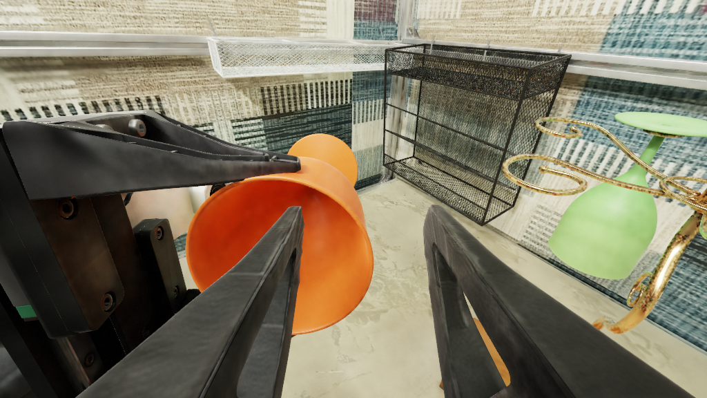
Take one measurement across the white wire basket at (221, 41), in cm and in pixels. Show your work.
Physical span: about 35.5 cm
Edge pixels: (211, 57), (384, 57)
Apparent span = 384 - 211 = 173 px
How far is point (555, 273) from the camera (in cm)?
52.8
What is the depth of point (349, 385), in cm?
35.9
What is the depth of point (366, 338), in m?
0.413
